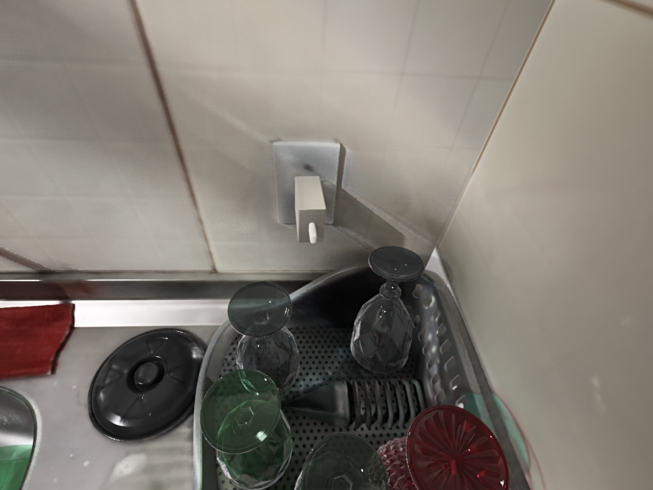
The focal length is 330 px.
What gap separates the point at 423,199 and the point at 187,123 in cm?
27.4

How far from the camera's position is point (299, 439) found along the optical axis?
38.5 centimetres

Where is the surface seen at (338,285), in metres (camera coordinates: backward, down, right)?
(-0.438, 0.054, 0.016)

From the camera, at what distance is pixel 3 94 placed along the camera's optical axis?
0.935 ft

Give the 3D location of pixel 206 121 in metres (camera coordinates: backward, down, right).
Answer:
(-0.312, -0.118, -0.115)

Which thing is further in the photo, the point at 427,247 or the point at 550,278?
the point at 427,247

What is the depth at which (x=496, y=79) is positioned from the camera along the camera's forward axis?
29.7 centimetres

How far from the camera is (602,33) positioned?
0.696 feet

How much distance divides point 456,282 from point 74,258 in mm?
508

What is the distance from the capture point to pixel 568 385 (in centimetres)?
23.8

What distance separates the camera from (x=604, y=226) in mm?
210

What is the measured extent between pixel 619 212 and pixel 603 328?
7.5 centimetres

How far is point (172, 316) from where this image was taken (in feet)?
1.59

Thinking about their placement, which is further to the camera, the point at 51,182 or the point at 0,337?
the point at 0,337

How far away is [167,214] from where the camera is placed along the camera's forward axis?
1.300 ft

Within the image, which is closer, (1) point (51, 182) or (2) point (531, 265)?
(2) point (531, 265)

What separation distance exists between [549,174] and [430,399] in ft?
0.94
